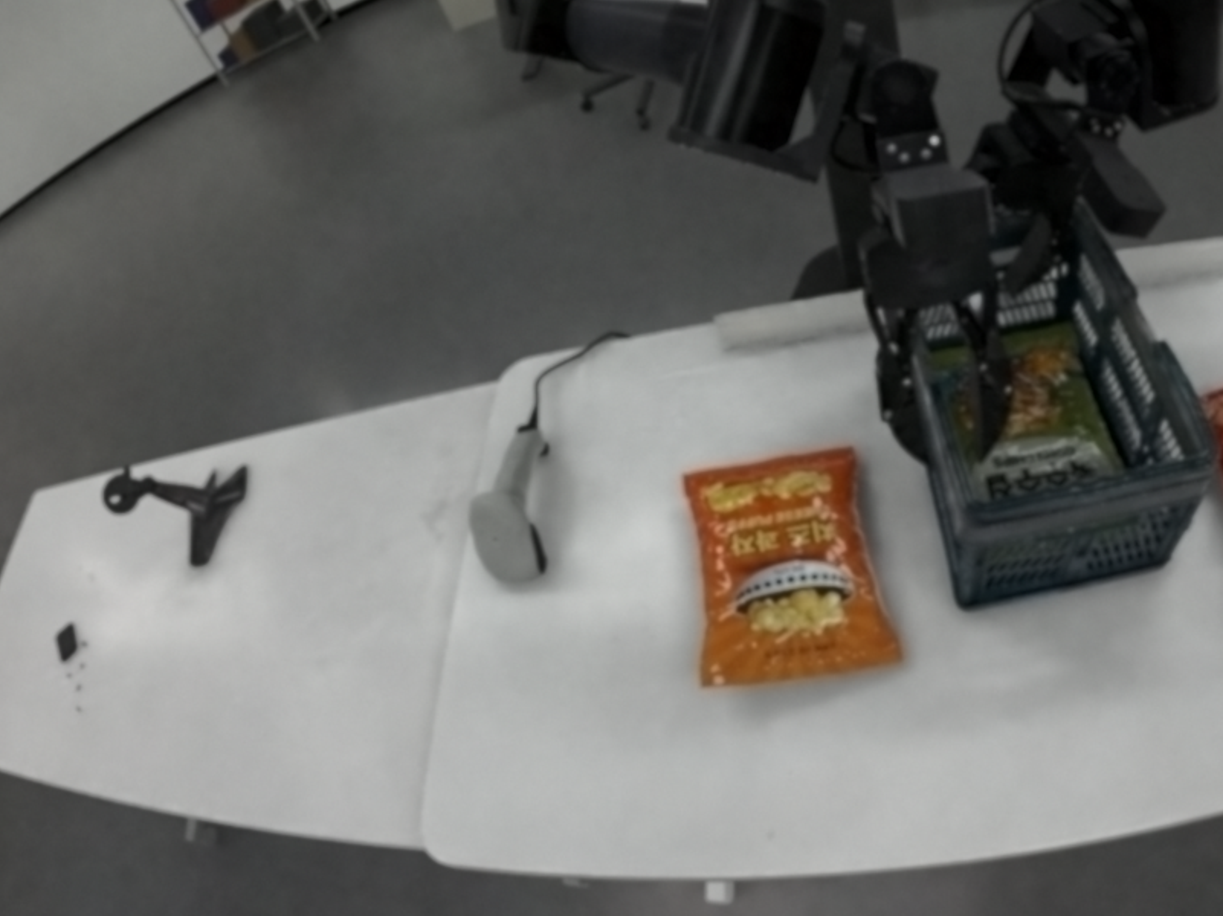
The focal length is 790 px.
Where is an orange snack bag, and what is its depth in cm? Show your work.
Location: (788, 608)
Edge pixels: (700, 579), (867, 556)
Span in the image = sqrt((867 - 700)^2 + (579 - 556)^2) = 169 px
Real span ≈ 14.3 cm
Depth = focal length * real span / span in the image = 790 * 14.3 / 169 = 66.8 cm
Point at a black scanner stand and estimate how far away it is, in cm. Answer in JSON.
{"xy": [223, 499], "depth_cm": 103.3}
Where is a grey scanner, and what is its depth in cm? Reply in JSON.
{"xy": [498, 513], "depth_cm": 73.0}
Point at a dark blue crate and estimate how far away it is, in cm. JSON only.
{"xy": [1177, 400], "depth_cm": 50.6}
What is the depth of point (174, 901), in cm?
140.6
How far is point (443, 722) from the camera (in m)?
0.70
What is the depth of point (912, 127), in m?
0.42
